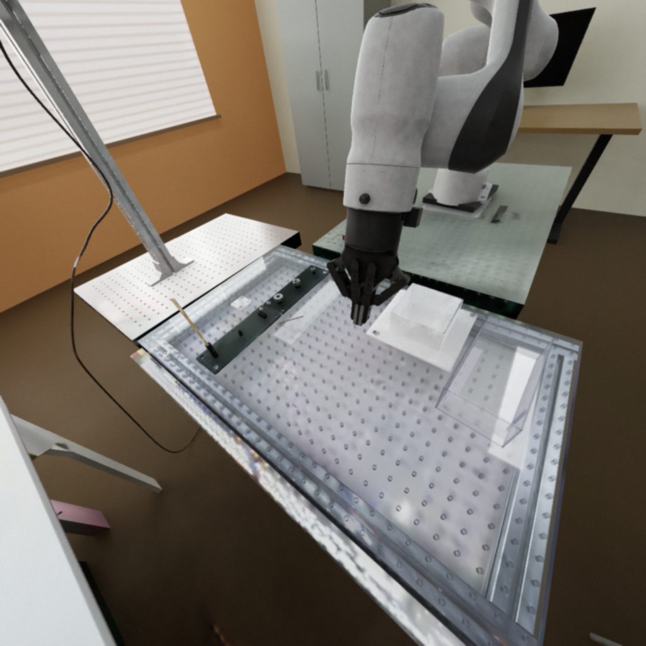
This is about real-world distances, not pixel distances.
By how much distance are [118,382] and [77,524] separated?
30.33 inches

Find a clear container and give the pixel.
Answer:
[505, 376]

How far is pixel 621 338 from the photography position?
4.436 feet

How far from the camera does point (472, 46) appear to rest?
60.9 cm

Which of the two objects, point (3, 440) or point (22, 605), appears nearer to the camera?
point (22, 605)

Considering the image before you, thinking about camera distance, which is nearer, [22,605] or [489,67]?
[489,67]

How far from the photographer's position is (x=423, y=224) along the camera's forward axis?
0.81 m

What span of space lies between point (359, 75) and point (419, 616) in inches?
23.18

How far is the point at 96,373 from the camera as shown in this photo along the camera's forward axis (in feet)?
5.13

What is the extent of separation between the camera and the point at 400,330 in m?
0.53

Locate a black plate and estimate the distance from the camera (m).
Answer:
[232,348], 0.560 m

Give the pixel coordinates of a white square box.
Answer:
(441, 336)

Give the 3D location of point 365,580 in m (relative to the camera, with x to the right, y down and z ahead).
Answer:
(0.052, 0.315, 0.317)

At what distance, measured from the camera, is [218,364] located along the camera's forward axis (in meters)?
0.53

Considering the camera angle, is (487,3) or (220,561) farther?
(220,561)

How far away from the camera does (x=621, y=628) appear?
0.72 metres

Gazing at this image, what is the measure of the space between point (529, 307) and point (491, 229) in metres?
1.13

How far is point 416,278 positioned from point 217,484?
111.9cm

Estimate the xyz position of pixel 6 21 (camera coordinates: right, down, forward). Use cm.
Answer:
(-52.7, -50.2, 43.1)

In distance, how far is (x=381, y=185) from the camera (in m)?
0.29
